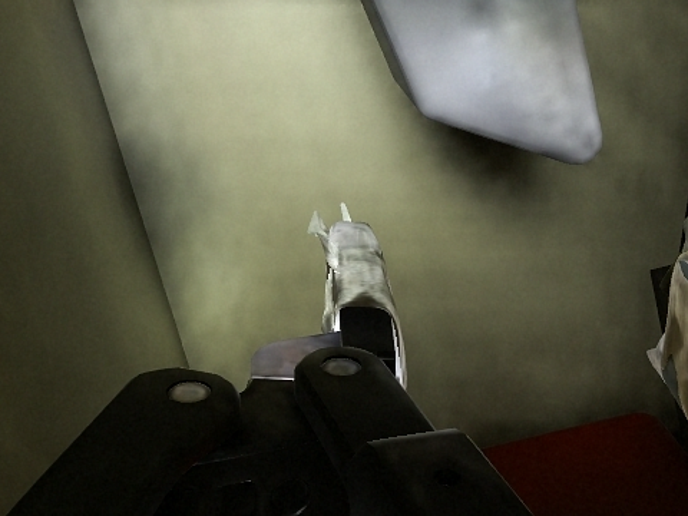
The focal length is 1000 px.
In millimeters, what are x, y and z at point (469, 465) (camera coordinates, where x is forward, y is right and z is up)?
(96, 12, -20)

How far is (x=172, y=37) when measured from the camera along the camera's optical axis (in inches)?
11.19

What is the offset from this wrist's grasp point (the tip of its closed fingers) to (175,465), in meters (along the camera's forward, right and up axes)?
(-0.075, -0.048, -0.019)

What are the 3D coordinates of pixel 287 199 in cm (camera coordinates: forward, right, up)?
(29.7, -1.7, 1.7)

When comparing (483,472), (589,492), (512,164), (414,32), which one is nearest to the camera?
(483,472)

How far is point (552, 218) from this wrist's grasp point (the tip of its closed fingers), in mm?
124

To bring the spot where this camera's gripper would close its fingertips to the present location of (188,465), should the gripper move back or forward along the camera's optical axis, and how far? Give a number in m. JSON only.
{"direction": "back", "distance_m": 0.072}

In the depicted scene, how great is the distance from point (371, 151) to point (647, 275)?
9.1cm

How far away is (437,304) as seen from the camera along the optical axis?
1.002 feet

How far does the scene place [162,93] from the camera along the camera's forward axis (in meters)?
0.288

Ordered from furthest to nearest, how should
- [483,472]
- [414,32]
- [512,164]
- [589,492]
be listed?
[512,164] > [589,492] > [414,32] > [483,472]

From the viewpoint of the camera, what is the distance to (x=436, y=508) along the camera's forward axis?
9.0 centimetres

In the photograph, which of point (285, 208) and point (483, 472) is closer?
point (483, 472)

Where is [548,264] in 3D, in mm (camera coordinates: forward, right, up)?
(303, 61, -2)

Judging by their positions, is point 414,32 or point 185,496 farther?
point 414,32

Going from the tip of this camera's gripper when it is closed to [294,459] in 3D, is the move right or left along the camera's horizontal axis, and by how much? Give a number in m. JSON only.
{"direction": "left", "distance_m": 0.036}

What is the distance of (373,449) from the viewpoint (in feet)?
0.322

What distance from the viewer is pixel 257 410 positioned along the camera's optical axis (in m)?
0.122

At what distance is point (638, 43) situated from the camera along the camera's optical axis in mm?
287

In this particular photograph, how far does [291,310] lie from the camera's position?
0.305 meters

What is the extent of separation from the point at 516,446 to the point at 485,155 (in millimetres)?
89

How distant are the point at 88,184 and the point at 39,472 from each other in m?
0.095

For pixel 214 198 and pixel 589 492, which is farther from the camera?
pixel 214 198

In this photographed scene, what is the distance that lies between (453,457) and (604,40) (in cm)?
21.5

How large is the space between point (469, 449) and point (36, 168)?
145 millimetres

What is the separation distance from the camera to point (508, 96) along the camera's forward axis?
7.73 inches
